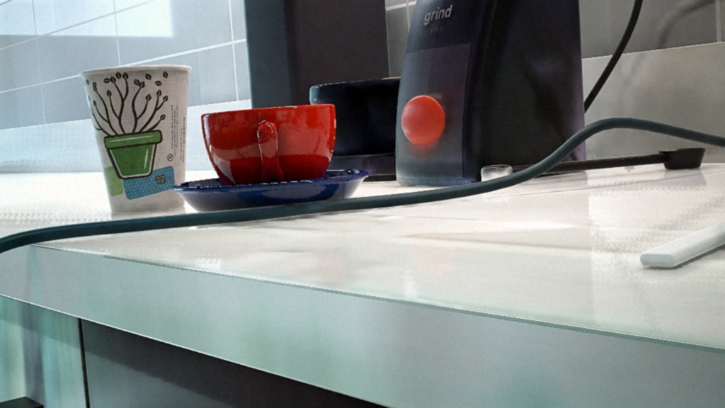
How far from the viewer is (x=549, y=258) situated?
352 mm

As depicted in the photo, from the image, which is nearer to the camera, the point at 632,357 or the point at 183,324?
the point at 632,357

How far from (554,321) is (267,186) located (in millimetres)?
344

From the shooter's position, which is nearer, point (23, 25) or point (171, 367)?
point (171, 367)

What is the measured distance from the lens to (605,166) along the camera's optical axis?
29.76 inches

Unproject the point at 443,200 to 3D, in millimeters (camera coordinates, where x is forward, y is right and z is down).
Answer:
(635, 56, -2)

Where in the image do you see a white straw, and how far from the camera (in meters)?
(683, 250), 0.317 meters

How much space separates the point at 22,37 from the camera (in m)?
2.121

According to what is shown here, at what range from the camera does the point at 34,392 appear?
59.6cm

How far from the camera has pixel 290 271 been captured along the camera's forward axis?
36.4 centimetres

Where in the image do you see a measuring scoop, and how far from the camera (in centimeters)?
(672,158), 76.8 centimeters

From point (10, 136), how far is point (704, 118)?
179.0 centimetres

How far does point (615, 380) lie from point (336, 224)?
0.311m

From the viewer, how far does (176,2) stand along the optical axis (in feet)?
5.137

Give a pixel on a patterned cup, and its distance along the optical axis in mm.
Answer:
[129, 100], 701 mm

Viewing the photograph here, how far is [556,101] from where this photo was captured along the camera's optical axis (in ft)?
2.618

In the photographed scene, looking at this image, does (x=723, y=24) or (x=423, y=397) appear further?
(x=723, y=24)

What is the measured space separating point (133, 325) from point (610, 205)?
274 mm

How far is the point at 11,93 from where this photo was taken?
2.212 metres

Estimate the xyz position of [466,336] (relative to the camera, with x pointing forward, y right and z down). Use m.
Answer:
(0.271, 0.031, 0.039)
